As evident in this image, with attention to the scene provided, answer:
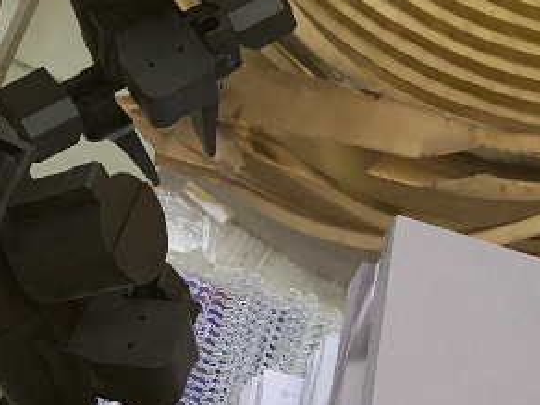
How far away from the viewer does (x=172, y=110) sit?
86.72 inches

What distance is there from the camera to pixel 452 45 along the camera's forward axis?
245.1 centimetres

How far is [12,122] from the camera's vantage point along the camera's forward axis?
2.24 meters

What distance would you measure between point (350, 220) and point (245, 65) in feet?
0.44

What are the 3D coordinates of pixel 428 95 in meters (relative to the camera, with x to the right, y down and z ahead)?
(0.106, -0.072, 2.496)

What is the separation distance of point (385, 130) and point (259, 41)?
0.727ft

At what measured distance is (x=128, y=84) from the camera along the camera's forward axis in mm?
2218

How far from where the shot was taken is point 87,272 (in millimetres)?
1848

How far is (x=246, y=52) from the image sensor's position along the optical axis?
2.55 metres

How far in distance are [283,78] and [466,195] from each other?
0.487 feet

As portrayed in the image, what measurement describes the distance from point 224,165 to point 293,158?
0.281 ft

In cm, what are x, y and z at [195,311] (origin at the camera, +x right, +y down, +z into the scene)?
(-3.9, 5.7, 192.8)

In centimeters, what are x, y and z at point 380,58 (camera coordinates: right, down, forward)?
(7.3, -9.6, 248.4)

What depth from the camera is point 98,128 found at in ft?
7.41

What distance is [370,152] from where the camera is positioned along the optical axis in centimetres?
254.5

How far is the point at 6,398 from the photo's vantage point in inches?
76.92

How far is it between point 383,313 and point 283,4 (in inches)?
13.83

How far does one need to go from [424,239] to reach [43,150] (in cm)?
32.1
